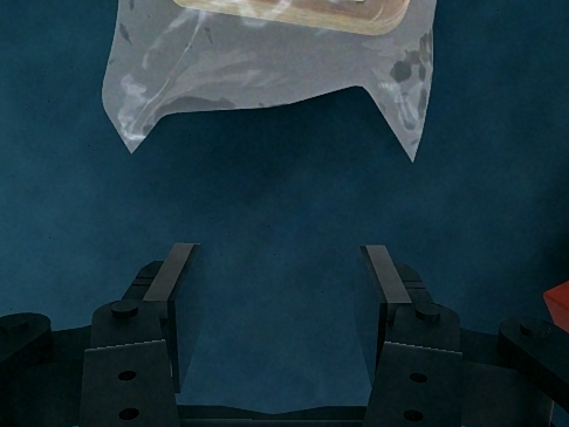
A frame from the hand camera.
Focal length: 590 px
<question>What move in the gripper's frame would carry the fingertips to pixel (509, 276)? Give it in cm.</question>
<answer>Right: 8.3 cm / down: 2.3 cm / forward: 5.8 cm.</answer>
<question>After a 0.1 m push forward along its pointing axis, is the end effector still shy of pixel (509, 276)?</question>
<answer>No.</answer>
